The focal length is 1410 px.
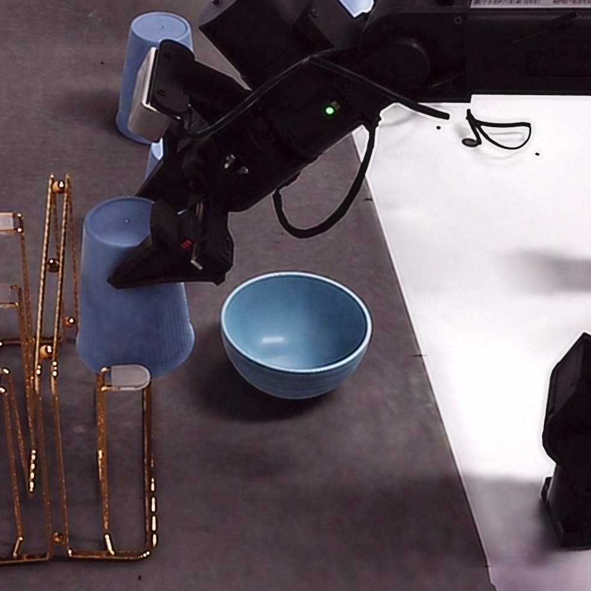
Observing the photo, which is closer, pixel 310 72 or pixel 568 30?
pixel 568 30

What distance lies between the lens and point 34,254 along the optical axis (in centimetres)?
124.4

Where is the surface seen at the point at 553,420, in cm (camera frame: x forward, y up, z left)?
(96.2, -8.5, -17.6)

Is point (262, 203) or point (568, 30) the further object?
point (262, 203)

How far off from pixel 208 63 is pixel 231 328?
468mm

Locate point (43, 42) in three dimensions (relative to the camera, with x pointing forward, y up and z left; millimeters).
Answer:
(1518, 272, 270)

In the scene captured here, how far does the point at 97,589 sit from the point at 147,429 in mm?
153

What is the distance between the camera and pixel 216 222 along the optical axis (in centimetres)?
88.1

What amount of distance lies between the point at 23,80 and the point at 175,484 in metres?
0.575

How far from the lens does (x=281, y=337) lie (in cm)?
117.3

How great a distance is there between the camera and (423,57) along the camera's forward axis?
0.810 meters

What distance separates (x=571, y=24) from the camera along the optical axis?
0.789 meters

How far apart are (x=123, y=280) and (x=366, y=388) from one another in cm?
29.1

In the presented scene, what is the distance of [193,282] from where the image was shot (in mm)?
1233

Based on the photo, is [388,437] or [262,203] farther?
[262,203]

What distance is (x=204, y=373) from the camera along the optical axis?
3.762 ft

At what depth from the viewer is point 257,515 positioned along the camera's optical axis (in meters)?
1.037
